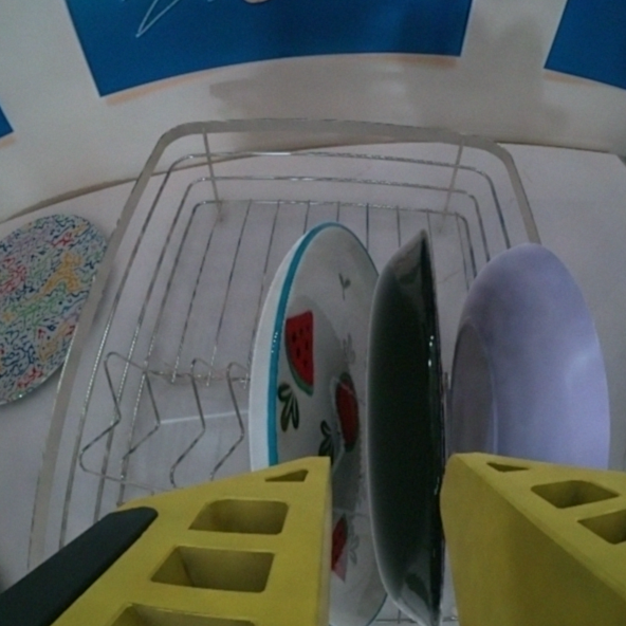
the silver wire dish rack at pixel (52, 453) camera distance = 7.6 inches
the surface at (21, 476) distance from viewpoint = 11.2 inches
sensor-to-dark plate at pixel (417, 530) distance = 3.9 inches
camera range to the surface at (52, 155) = 16.2 inches
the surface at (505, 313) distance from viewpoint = 5.7 inches
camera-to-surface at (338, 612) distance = 5.5 inches
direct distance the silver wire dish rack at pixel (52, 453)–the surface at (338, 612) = 7.2 inches
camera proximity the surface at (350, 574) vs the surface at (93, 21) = the surface at (350, 574)
